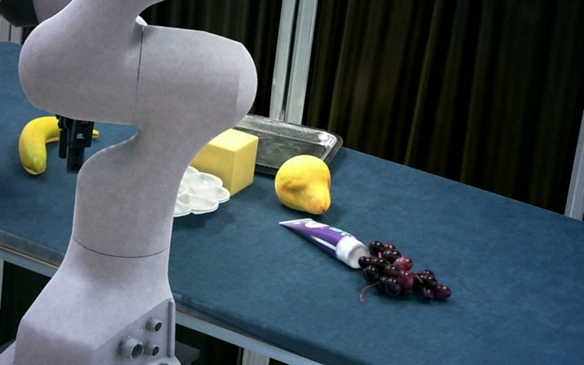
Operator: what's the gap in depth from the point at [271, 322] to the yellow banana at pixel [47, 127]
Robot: 1.4 feet.
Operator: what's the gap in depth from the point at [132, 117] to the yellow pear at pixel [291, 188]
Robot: 1.9 feet.
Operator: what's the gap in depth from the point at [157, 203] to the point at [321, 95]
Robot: 3.1 feet.
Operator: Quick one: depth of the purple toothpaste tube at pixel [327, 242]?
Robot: 9.2 feet.
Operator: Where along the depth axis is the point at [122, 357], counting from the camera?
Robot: 7.9 feet.
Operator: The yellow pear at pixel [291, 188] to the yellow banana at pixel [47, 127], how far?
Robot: 1.2 feet.
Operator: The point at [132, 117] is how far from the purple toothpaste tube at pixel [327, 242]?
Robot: 1.8 feet.
